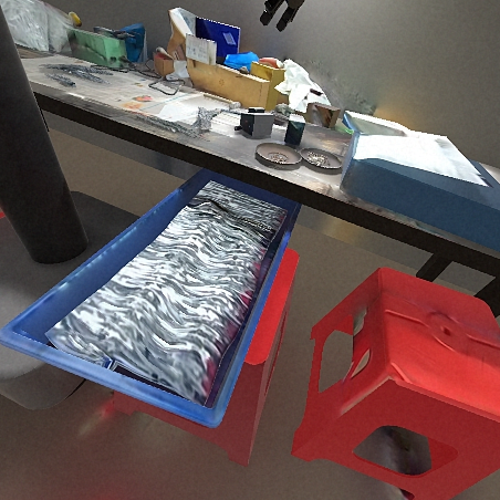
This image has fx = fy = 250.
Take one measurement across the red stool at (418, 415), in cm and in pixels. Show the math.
Actual size ≈ 50.1 cm
Opposite edges: (394, 485), (461, 293)
Size in pixels = √((461 − 394)² + (485 − 293)²) = 203 px
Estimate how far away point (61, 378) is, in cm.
56.8
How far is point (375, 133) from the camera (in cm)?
64.1
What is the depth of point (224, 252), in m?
0.520
